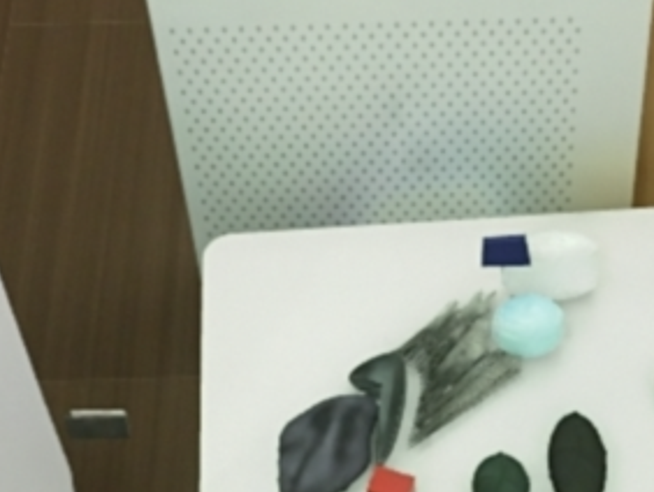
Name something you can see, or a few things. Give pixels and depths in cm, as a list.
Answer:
- dark grey cloth (346, 428): 226.9 cm
- pale turquoise blob (529, 335): 230.8 cm

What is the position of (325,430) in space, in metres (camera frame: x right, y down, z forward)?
(-0.001, 0.222, 2.270)

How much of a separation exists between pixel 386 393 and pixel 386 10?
1.584 feet

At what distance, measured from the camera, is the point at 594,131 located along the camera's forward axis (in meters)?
2.548

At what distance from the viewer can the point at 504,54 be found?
2.433 metres

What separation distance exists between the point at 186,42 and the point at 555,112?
50.1cm

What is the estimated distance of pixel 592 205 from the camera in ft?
8.771

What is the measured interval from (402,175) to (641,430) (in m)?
0.547

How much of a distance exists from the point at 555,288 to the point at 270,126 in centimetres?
45.8

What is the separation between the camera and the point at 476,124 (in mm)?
2541

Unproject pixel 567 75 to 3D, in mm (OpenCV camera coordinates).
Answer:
(315, -224, 2462)

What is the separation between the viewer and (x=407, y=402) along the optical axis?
2336 mm

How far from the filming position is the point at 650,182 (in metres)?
2.786

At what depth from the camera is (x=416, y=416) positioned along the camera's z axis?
7.529 ft

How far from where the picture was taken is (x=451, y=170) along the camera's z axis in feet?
8.589
